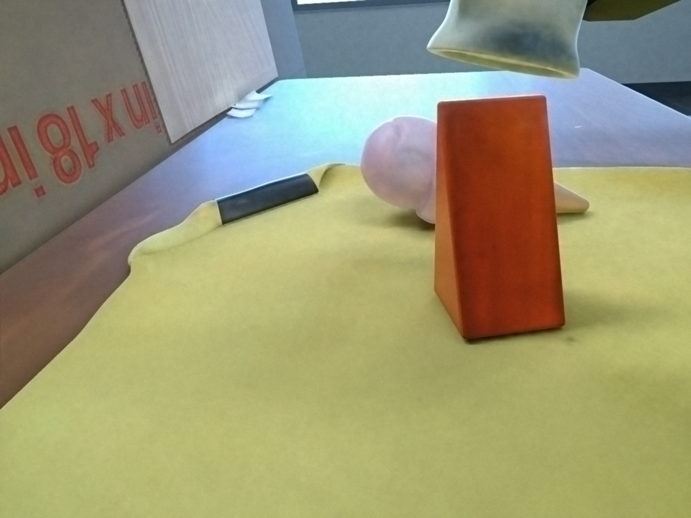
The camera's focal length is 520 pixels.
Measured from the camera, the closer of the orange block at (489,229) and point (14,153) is the orange block at (489,229).
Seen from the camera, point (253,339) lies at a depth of 0.146 meters.
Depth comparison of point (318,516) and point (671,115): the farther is point (671,115).
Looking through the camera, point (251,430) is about 0.115 meters away.
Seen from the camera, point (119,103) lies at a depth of 0.289 meters.
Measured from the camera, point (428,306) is 0.156 meters away.
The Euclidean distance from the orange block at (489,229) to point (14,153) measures 0.192 meters.
